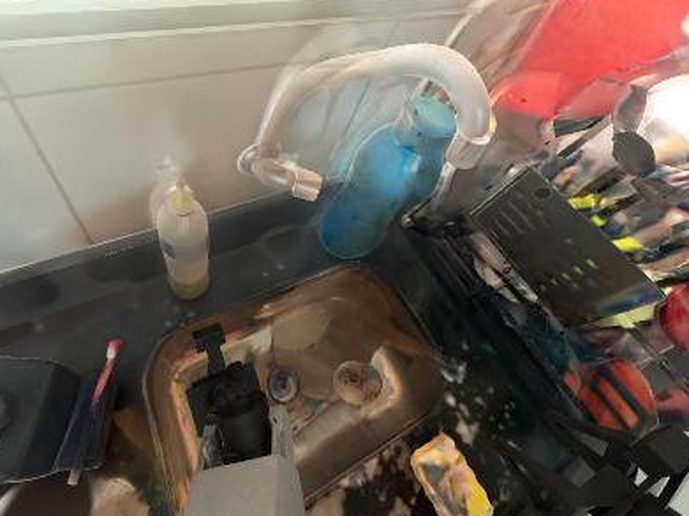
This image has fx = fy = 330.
Q: Let me know the depth of the black dish rack at (518,224).
A: About 0.486 m.
Q: how far away is the point at (187,221) from the black soap dispenser at (55,390)
A: About 0.231 m.
Q: What's the distance to the white tap at (476,117) from the camera position?
A: About 0.266 m.
Q: I'd like to know the distance between the white tap at (476,117) and the black dish rack at (518,224).
A: About 0.257 m.
Q: Using depth, how far is the point at (201,465) from the point at (365,178)?
A: About 0.393 m.
Q: How far away does the black soap dispenser at (55,390) sit from the point where this was shot?
A: About 0.308 m.
Q: depth of the point at (201,465)
A: About 0.320 m.
